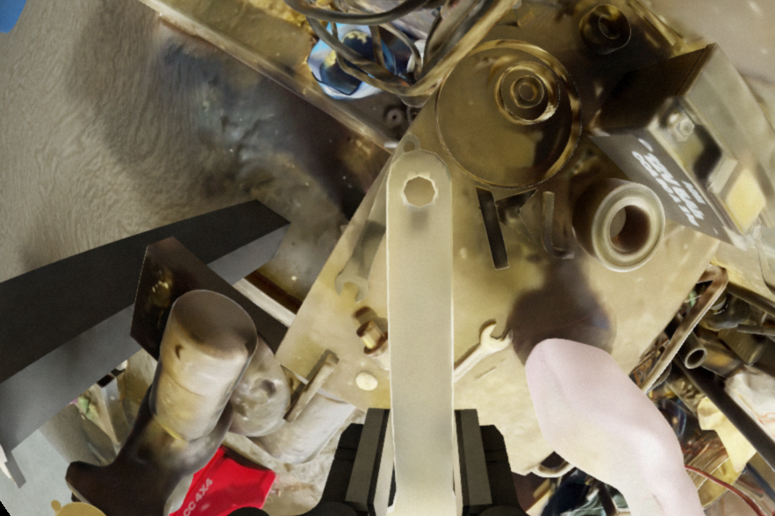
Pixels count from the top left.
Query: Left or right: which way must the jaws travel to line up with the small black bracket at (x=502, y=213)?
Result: right
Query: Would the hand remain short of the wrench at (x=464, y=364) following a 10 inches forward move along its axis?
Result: no
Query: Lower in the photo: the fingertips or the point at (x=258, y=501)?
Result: the point at (x=258, y=501)
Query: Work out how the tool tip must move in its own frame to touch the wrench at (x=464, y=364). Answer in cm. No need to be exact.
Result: 3 centimetres to the right, 9 centimetres down, 17 centimetres forward
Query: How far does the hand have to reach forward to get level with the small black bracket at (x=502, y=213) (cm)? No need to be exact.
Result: 17 centimetres
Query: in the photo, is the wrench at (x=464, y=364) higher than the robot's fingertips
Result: yes
